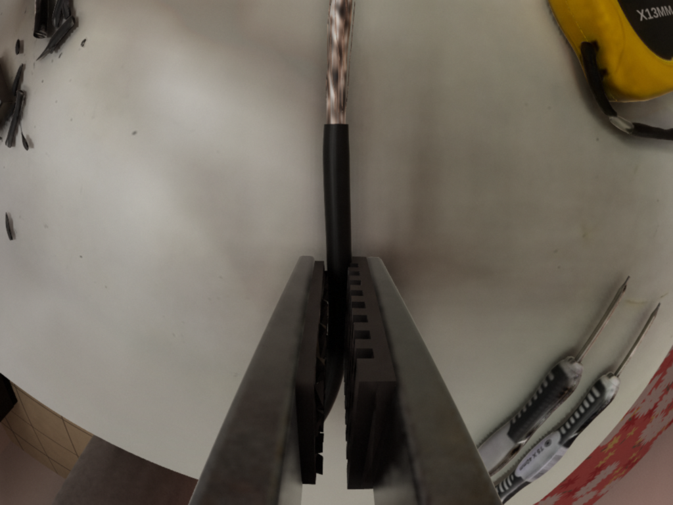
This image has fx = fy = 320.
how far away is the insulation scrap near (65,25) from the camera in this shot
2.3 inches

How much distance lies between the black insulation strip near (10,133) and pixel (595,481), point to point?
50.0 inches

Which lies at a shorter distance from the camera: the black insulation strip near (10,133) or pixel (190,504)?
pixel (190,504)

